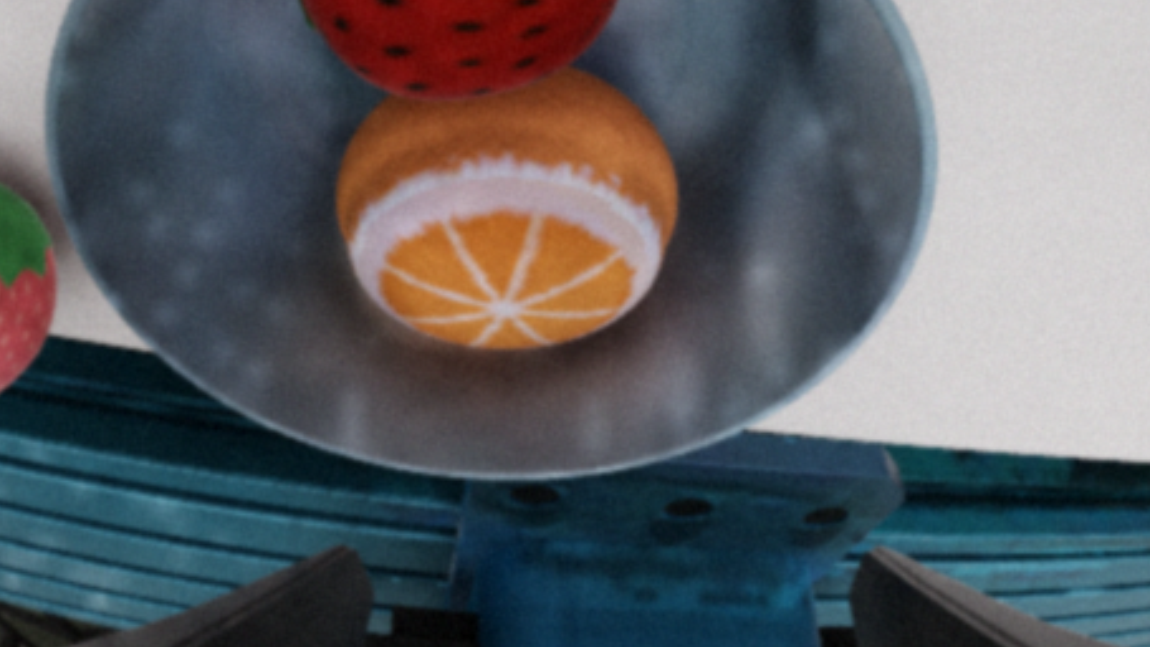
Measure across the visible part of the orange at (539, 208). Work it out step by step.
Physical span ~ 5.2 cm
Edges: (344, 239), (676, 187)
Span in the image = sqrt((676 - 344)**2 + (239 - 187)**2) = 336 px
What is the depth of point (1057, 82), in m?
0.147
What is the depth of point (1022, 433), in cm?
25.2
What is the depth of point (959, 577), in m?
0.351
